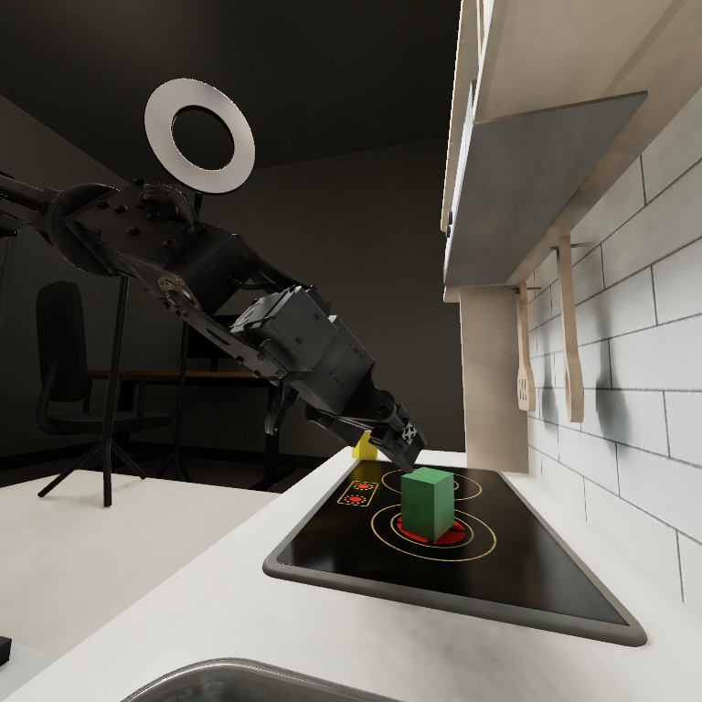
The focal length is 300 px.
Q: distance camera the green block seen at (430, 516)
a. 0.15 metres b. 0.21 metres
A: b.
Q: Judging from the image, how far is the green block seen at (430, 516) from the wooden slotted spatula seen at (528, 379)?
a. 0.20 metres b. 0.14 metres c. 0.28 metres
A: a.
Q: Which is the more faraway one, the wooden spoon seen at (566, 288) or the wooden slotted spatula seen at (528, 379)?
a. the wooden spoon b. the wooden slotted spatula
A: b.
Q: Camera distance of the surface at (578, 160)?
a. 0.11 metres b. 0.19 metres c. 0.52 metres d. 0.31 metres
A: b.
